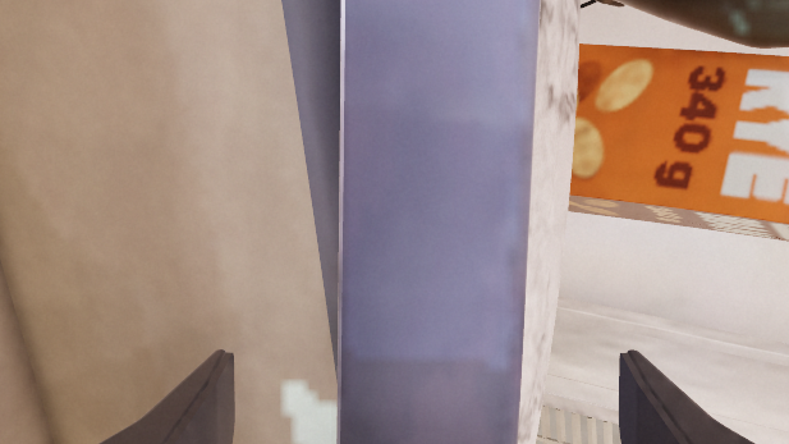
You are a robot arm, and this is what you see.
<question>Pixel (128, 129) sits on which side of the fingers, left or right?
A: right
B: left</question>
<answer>B</answer>
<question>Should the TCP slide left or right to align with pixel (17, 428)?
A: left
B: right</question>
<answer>A</answer>
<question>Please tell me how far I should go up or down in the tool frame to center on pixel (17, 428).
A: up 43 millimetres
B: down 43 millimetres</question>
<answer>B</answer>
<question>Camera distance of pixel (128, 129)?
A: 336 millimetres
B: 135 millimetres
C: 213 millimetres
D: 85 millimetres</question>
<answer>C</answer>
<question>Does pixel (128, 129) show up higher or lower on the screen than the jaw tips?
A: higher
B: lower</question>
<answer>A</answer>
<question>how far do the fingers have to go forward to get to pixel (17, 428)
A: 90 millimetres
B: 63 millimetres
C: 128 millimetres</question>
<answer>A</answer>
